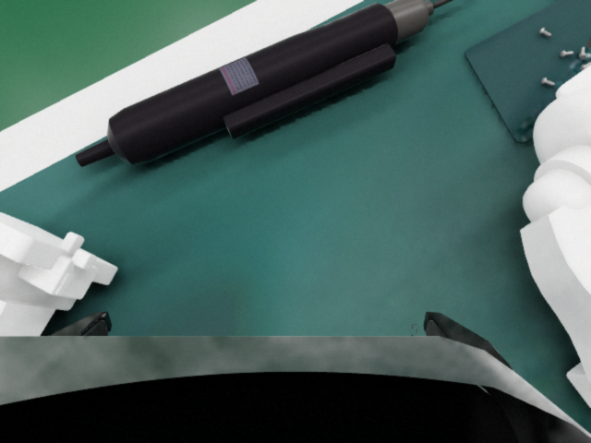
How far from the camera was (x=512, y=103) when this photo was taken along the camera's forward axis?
11.49 inches

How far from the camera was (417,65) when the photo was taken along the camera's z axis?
305mm

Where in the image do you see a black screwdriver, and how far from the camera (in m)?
(275,87), 0.274 m

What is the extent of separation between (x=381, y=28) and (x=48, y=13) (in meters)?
0.23

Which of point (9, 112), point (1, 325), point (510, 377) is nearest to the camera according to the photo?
point (510, 377)

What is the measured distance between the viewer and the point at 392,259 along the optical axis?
0.883ft

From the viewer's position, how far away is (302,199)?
282mm

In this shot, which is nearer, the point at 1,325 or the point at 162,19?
the point at 1,325

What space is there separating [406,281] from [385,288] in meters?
0.01

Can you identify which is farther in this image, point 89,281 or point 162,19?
point 162,19

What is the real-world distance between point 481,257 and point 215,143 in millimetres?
174

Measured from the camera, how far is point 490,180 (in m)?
0.28

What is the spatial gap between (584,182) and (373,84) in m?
0.14

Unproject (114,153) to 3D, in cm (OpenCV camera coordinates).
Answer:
(-10.7, -4.0, 27.6)

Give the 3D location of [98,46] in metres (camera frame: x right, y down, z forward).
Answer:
(-0.134, -0.119, 0.318)

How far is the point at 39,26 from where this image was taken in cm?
32.5

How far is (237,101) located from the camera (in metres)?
0.27

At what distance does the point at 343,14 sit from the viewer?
0.32m
